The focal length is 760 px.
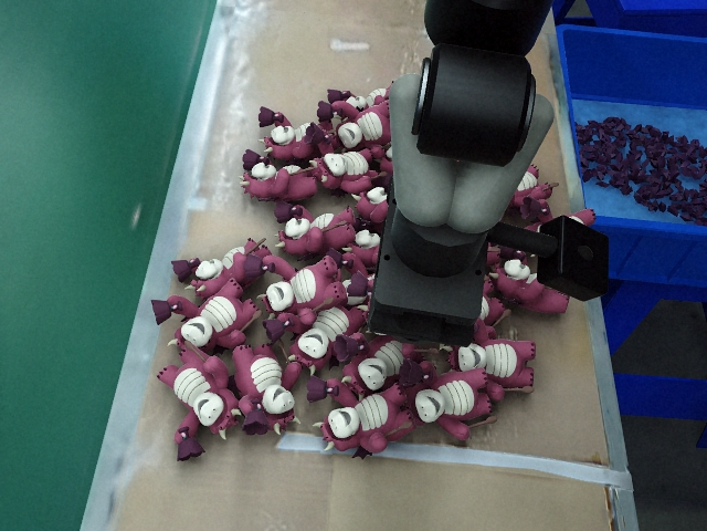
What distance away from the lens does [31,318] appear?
2.271 ft

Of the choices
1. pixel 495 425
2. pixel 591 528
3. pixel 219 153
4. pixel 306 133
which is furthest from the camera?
pixel 219 153

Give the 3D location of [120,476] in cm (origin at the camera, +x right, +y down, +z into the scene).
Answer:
(-18.6, 16.8, 60.8)

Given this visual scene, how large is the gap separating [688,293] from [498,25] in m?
0.882

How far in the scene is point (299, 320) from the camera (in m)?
0.670

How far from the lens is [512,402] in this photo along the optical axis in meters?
0.668

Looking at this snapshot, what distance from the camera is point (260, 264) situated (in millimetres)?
671

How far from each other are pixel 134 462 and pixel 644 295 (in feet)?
2.668

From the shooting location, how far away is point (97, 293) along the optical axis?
0.712 meters

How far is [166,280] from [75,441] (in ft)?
0.555

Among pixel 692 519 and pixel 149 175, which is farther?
pixel 692 519

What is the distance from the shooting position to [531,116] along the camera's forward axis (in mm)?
382

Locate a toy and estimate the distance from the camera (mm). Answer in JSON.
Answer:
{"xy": [344, 427], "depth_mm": 609}

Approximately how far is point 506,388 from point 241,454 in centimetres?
22.9

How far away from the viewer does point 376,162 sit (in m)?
0.827

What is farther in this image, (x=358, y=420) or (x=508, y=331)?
(x=508, y=331)

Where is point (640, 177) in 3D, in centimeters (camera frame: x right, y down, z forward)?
(42.9, -13.1, 114.0)

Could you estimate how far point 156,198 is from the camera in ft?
2.569
